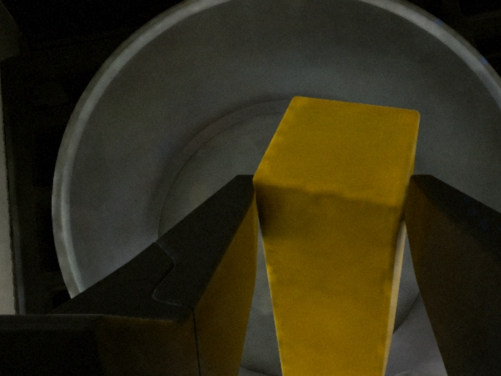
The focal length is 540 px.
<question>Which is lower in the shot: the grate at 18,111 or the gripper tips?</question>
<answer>The gripper tips.</answer>
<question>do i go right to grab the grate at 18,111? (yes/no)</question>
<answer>No.</answer>
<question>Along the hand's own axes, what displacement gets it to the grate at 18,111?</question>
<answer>Left 6.7 inches / down 2.5 inches / forward 8.4 inches.</answer>
